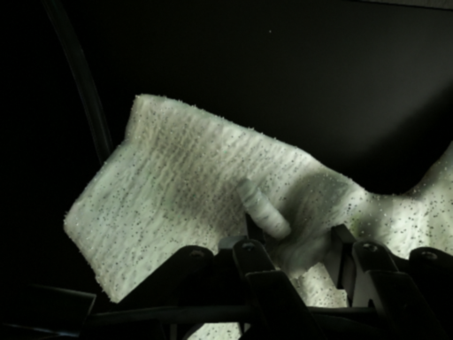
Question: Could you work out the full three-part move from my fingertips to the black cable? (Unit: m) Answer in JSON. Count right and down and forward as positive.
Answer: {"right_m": -0.091, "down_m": -0.039, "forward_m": 0.007}

